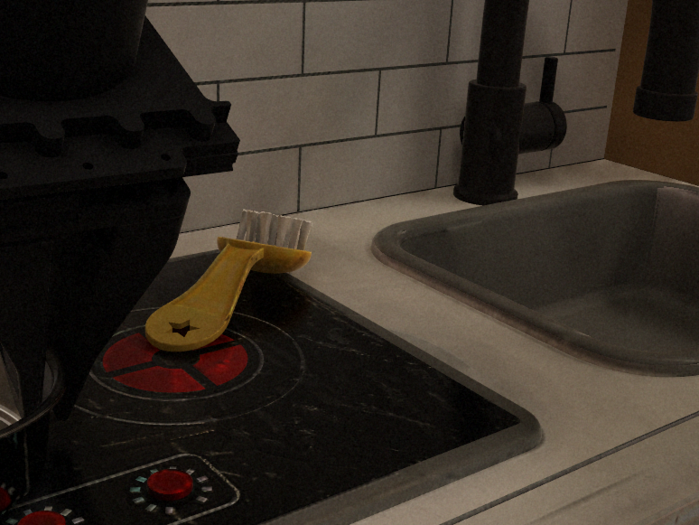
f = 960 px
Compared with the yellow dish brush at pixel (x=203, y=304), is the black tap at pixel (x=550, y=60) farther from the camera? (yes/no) Yes.
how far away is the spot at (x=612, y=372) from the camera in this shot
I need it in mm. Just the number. 356
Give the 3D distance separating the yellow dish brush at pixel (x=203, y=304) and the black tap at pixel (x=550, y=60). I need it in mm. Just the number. 287
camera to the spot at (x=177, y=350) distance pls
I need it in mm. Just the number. 340
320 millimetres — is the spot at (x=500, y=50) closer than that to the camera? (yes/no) No.
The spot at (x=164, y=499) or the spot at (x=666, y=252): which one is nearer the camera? spot at (x=164, y=499)
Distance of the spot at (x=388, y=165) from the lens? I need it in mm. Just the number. 544
